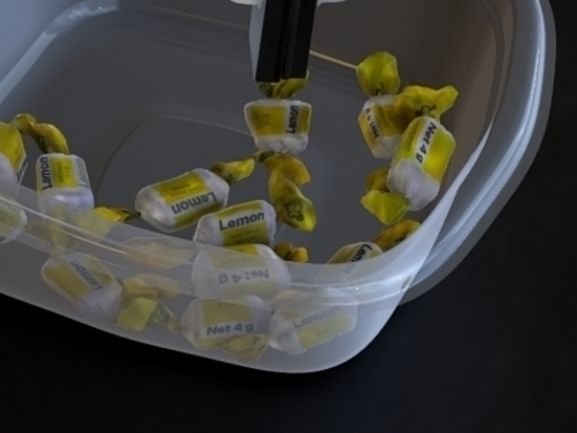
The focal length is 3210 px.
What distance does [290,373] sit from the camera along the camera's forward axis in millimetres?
851

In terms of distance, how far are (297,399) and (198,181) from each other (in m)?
0.074

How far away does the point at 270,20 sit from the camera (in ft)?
2.854

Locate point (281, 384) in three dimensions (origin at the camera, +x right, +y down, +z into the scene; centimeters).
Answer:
(-0.2, 4.4, 84.8)

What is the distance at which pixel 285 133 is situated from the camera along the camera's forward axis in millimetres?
901

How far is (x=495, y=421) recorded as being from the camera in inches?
33.26

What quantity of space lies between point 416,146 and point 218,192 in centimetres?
5.7

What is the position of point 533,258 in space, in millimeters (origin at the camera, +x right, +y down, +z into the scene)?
(68, 12, 890)

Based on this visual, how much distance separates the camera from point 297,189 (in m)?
0.883

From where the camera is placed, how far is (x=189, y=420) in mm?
836

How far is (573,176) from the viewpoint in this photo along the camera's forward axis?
3.005 ft

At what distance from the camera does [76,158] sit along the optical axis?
0.880m
